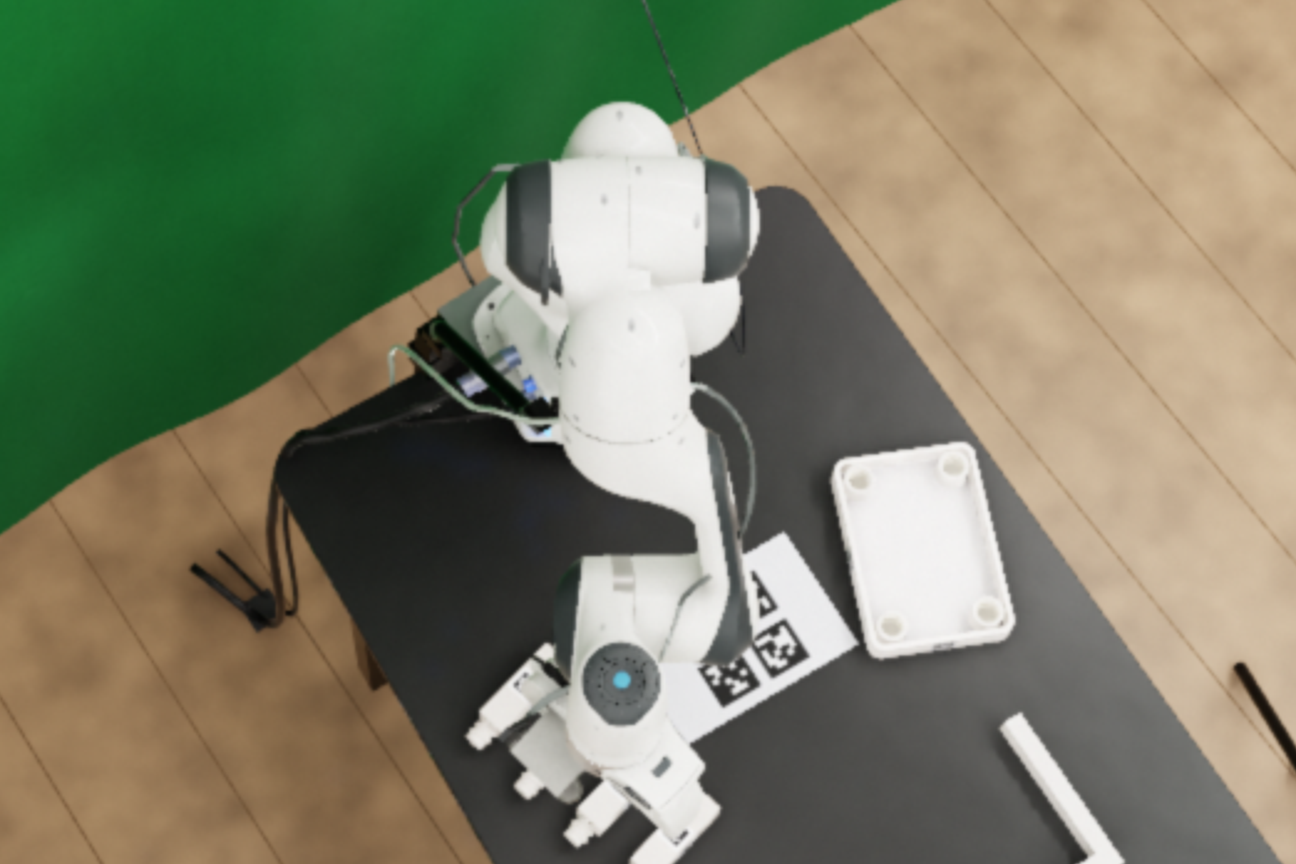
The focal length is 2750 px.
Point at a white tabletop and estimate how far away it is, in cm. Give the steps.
Position in the image: (909, 537)
Opposite edges: (901, 451), (943, 647)
Apparent span = √((943 - 901)² + (647 - 451)²) = 200 px
True span ≈ 21.6 cm
Depth = focal length × true span / apparent span = 2750 × 21.6 / 200 = 297.0 cm
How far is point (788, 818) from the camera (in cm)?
278.3
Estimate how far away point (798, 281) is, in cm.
302.9
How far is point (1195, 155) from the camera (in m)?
3.904
